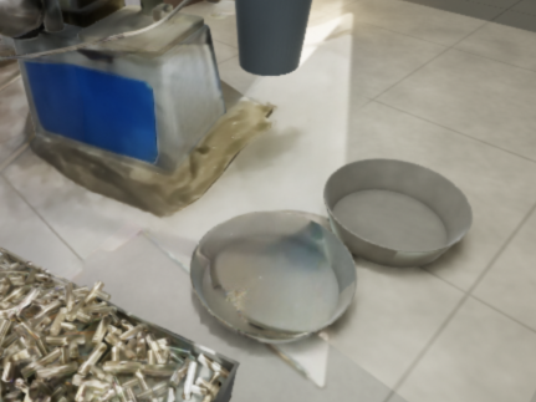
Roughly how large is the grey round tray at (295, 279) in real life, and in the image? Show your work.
Actual span ≈ 35.3 cm
Edges: (190, 277), (356, 277)
Apparent span = 356 - 190 = 166 px
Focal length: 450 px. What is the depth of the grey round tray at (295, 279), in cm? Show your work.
Distance from the camera = focal length * actual span / apparent span = 450 * 35.3 / 166 = 95.7 cm
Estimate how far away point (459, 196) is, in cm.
109.3
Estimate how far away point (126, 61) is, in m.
1.089
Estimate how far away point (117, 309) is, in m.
0.654
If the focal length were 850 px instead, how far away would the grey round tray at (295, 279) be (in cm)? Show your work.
Distance from the camera = focal length * actual span / apparent span = 850 * 35.3 / 166 = 180.8 cm
